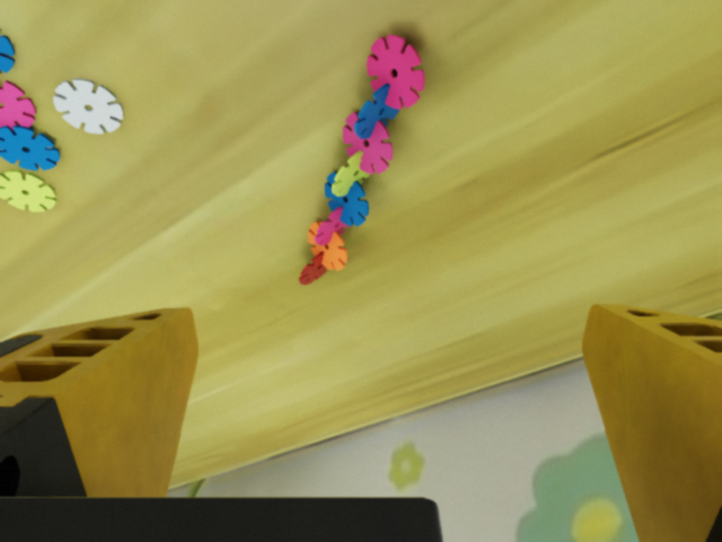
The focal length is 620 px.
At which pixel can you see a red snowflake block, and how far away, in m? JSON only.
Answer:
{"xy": [308, 277], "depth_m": 0.395}

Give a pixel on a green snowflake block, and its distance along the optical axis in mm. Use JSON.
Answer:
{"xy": [34, 190], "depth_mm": 357}

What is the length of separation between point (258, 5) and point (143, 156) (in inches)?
4.53

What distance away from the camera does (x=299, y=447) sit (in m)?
0.677

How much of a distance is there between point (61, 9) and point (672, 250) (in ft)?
1.226

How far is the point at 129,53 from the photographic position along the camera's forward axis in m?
0.288

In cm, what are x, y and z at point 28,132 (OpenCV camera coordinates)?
(-17.2, -7.2, 32.1)

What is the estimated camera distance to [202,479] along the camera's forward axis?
76.0 cm

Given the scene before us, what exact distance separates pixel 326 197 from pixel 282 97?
6.9cm

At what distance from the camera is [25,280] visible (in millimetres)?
431

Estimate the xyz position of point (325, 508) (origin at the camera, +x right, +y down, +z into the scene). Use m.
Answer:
(-0.004, 0.025, 0.064)

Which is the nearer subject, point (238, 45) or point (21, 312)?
point (238, 45)

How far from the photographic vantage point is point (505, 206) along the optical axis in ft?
1.215

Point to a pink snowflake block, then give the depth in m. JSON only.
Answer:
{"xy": [403, 87], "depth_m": 0.282}

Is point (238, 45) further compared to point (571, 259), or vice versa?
point (571, 259)

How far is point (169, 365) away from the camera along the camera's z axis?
0.433 feet

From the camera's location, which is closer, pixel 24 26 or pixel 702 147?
pixel 24 26

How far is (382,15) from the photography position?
0.895 feet

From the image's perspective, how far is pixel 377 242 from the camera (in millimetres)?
397

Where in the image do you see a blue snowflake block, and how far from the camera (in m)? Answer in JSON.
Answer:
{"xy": [43, 155], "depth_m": 0.335}

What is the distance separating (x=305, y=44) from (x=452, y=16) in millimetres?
68
